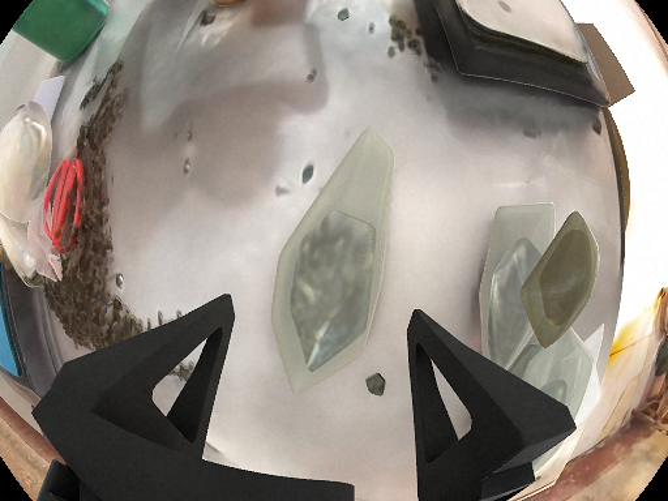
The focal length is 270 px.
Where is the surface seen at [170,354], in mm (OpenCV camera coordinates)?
(-46, 29, 62)

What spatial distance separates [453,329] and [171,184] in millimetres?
234

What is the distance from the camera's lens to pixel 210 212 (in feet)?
0.571

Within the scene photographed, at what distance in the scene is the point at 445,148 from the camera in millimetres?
172

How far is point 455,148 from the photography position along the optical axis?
172 mm

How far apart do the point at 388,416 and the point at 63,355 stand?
35.2 centimetres

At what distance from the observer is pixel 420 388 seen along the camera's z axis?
9.0cm

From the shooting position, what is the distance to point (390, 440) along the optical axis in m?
0.180

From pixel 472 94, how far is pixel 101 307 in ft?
1.168

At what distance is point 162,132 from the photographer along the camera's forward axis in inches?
6.76

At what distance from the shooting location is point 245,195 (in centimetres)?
17.3

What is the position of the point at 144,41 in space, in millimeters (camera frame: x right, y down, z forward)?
(-195, -215, 168)

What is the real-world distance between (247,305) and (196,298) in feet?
0.132

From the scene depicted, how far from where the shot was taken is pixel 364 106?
17.1 centimetres

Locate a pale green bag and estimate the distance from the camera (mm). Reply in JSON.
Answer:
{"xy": [345, 279], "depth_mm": 144}

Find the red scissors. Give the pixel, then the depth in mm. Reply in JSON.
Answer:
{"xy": [61, 195], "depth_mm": 156}
